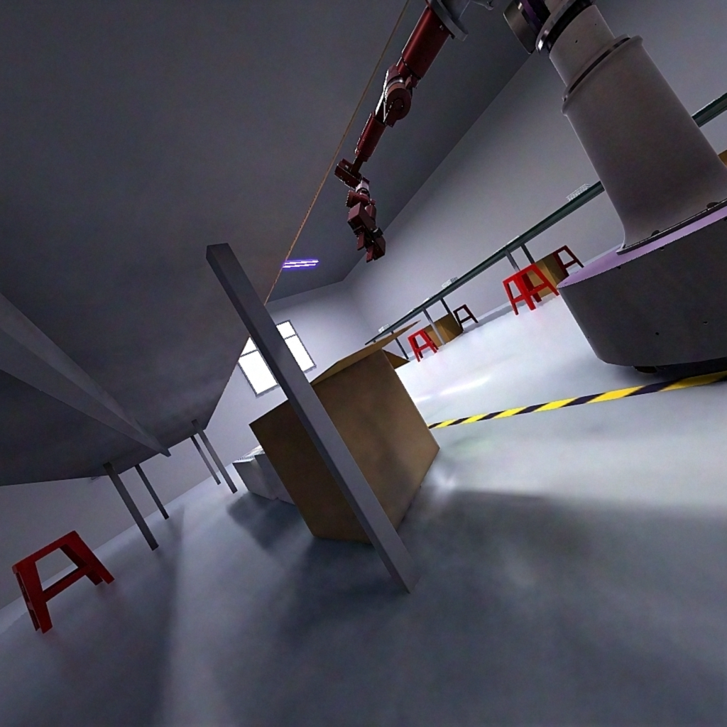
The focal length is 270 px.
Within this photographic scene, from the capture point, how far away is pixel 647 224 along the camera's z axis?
0.650 meters

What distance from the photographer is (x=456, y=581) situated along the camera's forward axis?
0.469 m

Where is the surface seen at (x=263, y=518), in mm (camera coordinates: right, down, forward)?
(-500, 772, 1333)

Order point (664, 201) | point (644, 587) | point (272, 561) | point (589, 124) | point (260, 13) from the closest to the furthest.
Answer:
point (260, 13) < point (644, 587) < point (664, 201) < point (589, 124) < point (272, 561)

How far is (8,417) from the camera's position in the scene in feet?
2.223

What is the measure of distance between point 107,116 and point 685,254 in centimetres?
89.7

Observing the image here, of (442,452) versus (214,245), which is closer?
(214,245)

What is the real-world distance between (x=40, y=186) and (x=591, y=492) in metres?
0.893

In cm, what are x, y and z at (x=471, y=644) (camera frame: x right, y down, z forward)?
(15.0, 38.9, 37.1)

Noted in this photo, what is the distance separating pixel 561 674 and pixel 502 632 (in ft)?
0.246

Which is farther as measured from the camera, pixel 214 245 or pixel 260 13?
pixel 214 245

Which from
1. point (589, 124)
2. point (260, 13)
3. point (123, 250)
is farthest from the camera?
point (589, 124)

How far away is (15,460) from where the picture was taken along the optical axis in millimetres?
977

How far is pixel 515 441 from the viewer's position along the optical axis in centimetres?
77.0

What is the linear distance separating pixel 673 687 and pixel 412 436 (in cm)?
66.2

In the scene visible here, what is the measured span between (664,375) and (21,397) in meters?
1.570

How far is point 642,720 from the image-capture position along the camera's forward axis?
0.245 m

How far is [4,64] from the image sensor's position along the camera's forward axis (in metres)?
0.206

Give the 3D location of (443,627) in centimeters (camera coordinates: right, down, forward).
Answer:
(12.2, 40.5, 41.0)

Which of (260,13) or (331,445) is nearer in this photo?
(260,13)

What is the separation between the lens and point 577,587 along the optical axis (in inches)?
14.39

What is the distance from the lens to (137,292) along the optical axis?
0.515 meters

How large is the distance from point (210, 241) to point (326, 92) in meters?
0.302
